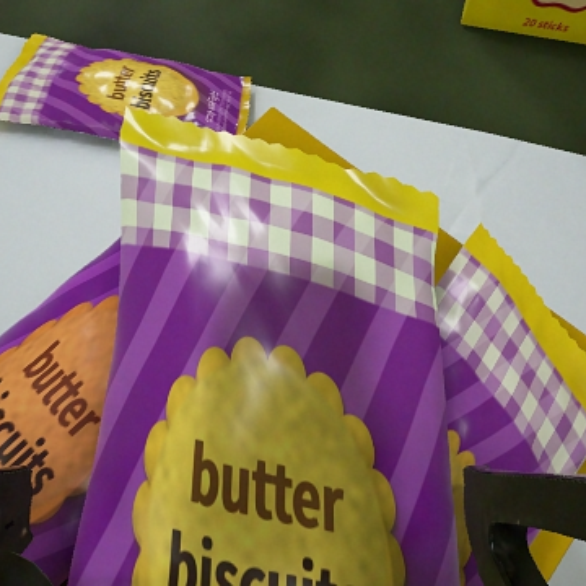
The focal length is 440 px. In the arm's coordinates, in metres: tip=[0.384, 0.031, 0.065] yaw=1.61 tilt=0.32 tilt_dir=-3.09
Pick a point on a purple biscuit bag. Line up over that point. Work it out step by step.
Purple biscuit bag: pixel (238, 386)
Where the gripper would land: (259, 484)
Gap right in the picture ≈ -0.002 m
Gap up in the picture ≈ 0.023 m
Picture right, in the arm's axes = (cos(yaw), sin(yaw)) = (cos(1.61), sin(1.61)) = (-0.039, 0.999)
Picture up, in the arm's axes = (-sin(yaw), cos(yaw)) = (-0.999, -0.039)
Move = gap right * picture right + gap up * picture up = -0.002 * (-0.039, 0.999) + 0.023 * (-0.999, -0.039) = (-0.023, -0.003) m
Goal = tip + move = (0.384, 0.031) + (-0.023, -0.003) = (0.361, 0.028) m
Distance to move = sqrt((-0.023)^2 + (-0.003)^2) = 0.023 m
Lined up before moving (within 0.02 m)? 0.023 >= 0.02, so no
